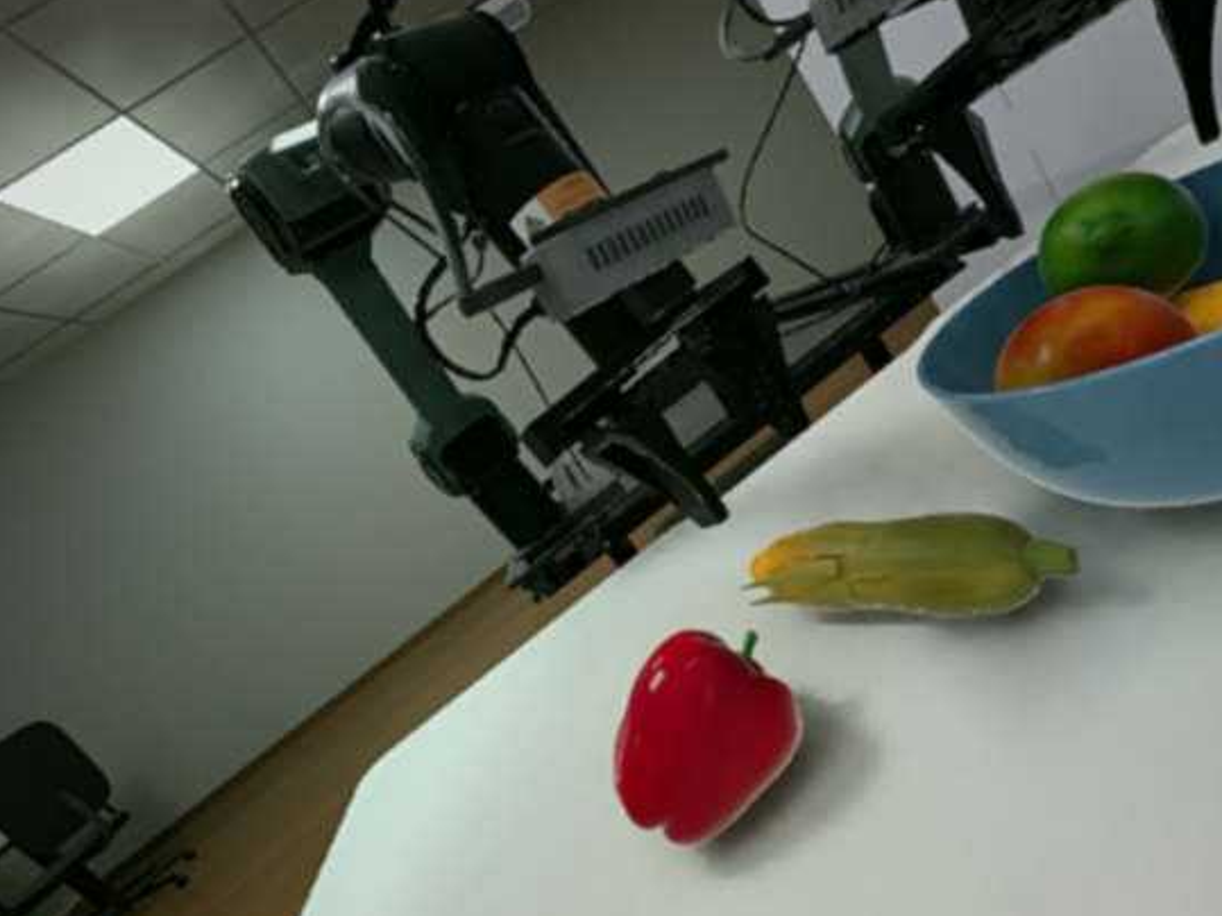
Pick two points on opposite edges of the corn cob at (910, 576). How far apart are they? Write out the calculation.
Physical span ~ 4.6 cm
Opposite edges: (910, 516), (910, 611)
Apparent span = 611 - 516 = 95 px
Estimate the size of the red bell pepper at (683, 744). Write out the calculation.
Physical span ~ 9.2 cm
Opposite edges: (622, 806), (762, 666)
Apparent span = sqrt((762 - 622)**2 + (806 - 666)**2) = 198 px
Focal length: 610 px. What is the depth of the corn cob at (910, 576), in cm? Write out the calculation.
Distance = focal length * physical span / apparent span = 610 * 4.6 / 95 = 29.5 cm
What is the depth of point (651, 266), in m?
0.21
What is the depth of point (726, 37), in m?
0.36
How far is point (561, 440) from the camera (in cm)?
26.2
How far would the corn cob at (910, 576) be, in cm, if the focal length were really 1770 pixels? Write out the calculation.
Distance = focal length * physical span / apparent span = 1770 * 4.6 / 95 = 85.7 cm
